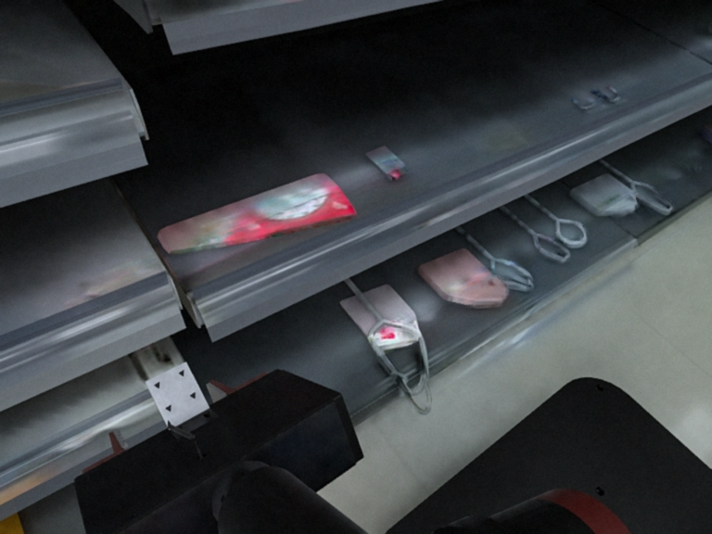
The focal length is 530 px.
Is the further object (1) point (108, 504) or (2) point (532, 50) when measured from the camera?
(2) point (532, 50)

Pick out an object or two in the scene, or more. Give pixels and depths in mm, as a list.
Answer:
- whitish packet (589, 194): 1495 mm
- red packet (221, 227): 632 mm

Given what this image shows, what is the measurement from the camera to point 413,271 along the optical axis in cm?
126.1

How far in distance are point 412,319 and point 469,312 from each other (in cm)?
14.2

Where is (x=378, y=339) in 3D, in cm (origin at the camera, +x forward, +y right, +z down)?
(110.7, 4.7, 15.1)

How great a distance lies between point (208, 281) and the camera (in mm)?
592

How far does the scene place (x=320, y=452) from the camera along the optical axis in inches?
11.70

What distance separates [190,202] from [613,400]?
29.38 inches

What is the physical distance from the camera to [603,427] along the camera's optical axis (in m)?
0.862

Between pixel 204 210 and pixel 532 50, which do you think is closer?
pixel 204 210

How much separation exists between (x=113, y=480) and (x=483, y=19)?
114.6cm

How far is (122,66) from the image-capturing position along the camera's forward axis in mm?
831

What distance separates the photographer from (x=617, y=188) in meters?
1.529

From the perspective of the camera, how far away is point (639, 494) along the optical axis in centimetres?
79.6

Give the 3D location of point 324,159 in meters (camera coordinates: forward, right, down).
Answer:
(0.761, -0.044, -0.153)

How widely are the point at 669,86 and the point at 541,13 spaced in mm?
335

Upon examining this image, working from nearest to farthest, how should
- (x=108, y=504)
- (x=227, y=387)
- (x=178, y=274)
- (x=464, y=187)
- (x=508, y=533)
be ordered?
(x=508, y=533), (x=108, y=504), (x=227, y=387), (x=178, y=274), (x=464, y=187)

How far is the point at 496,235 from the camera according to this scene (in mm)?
1378
